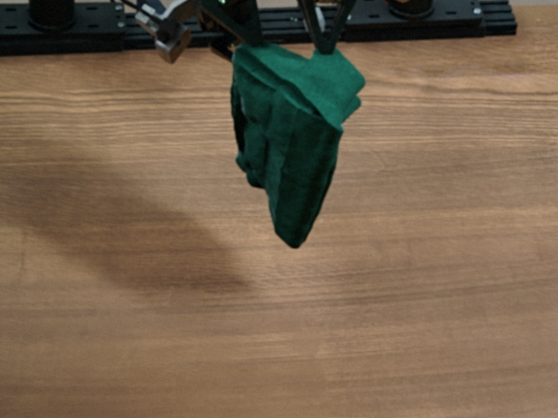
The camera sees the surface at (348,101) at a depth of 2.5 m.
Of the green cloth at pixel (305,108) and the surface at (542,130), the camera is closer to the green cloth at pixel (305,108).
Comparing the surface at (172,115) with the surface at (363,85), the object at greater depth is the surface at (172,115).
